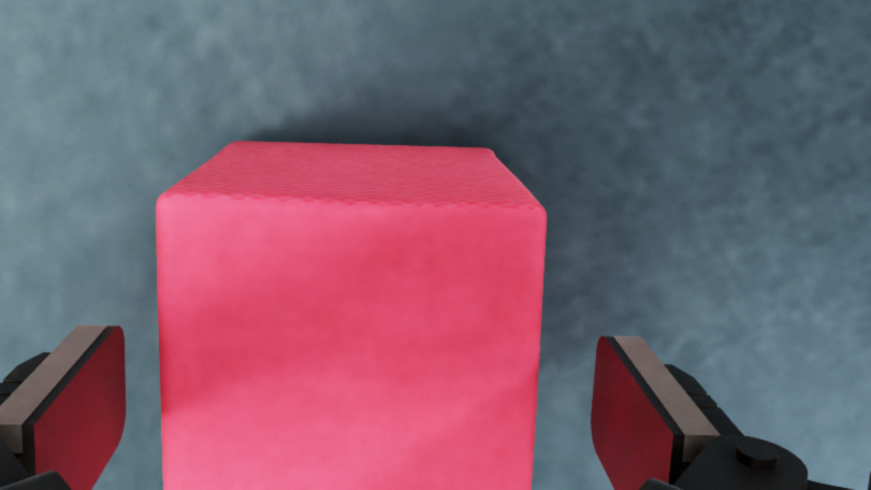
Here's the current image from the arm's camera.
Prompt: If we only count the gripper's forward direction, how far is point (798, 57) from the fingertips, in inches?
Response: Close to 2.6 inches.

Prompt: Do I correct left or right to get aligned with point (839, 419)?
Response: right

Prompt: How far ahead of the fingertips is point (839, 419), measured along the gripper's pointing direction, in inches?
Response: Still 2.6 inches.

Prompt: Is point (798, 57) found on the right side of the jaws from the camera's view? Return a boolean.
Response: true

